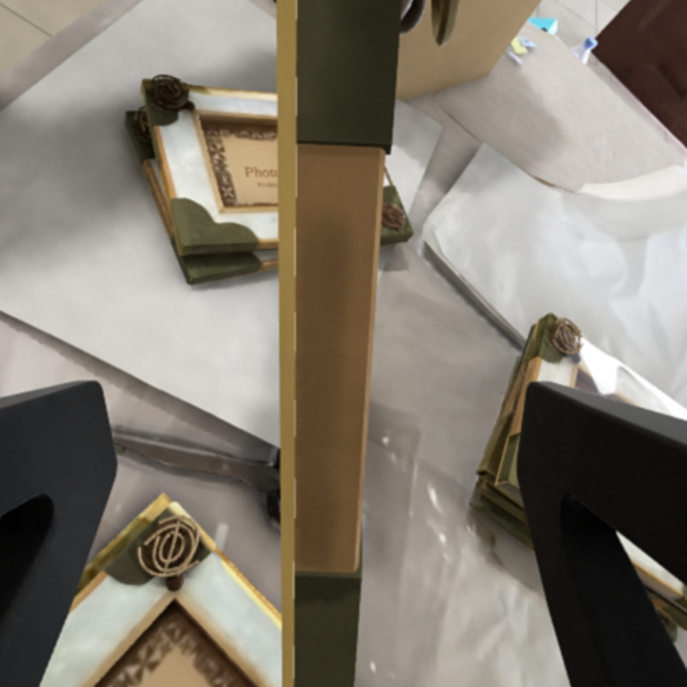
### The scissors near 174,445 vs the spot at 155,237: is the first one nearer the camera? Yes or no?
yes

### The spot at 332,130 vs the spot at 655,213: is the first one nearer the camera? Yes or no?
yes

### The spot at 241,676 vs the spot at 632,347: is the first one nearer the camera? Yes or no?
yes

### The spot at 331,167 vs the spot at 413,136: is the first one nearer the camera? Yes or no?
yes

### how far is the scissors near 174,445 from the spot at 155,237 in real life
roughly 18.2 cm

